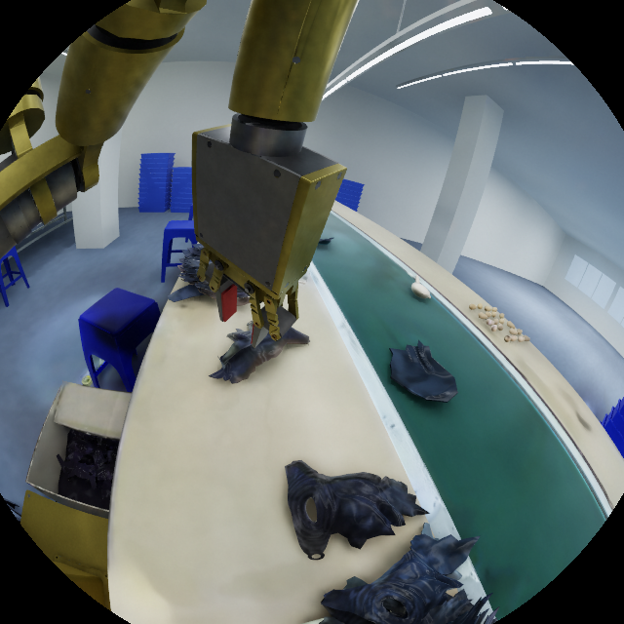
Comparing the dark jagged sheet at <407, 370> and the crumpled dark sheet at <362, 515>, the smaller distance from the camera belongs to the crumpled dark sheet.
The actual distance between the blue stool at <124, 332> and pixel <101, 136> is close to 0.802 meters.
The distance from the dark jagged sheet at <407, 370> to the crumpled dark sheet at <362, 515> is 0.282 meters.
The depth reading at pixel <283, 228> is 0.128 meters.
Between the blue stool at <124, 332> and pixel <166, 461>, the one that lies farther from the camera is the blue stool at <124, 332>.
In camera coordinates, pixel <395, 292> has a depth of 0.702 meters.
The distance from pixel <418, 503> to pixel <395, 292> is 0.579 meters.
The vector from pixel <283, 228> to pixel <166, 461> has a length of 0.255 meters.
